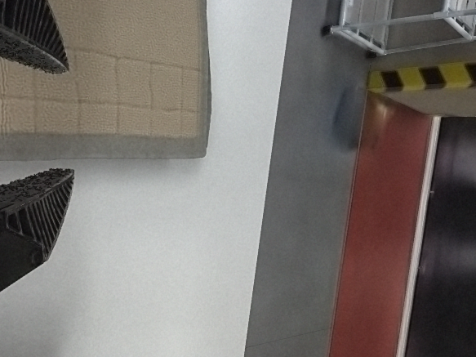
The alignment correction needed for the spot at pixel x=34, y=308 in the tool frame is 2.8 inches left and 5.5 inches down.
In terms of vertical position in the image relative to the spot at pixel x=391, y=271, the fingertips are further up.
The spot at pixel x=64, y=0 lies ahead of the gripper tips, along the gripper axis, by 3.3 inches.
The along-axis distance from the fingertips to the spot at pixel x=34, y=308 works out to 3.3 inches.
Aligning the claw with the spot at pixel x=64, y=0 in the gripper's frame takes 1.4 inches left and 3.1 inches up.
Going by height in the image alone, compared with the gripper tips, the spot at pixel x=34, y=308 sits lower.
